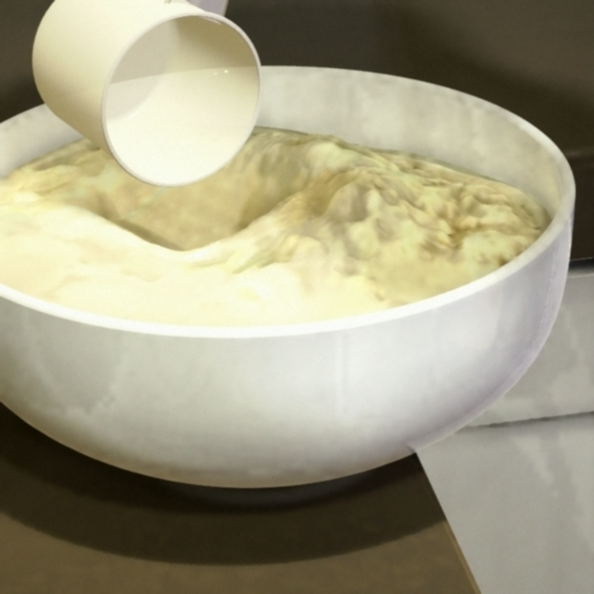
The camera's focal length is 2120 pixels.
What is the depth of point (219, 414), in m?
0.476
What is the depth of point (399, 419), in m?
0.487
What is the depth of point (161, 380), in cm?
47.4
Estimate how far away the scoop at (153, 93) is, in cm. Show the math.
Real size ≈ 6.1 cm
Opposite edges: (39, 93), (262, 93)
Apparent size = 262 − 39 = 223 px
Distance = focal length × real size / apparent size = 2120 × 6.1 / 223 = 58.0 cm
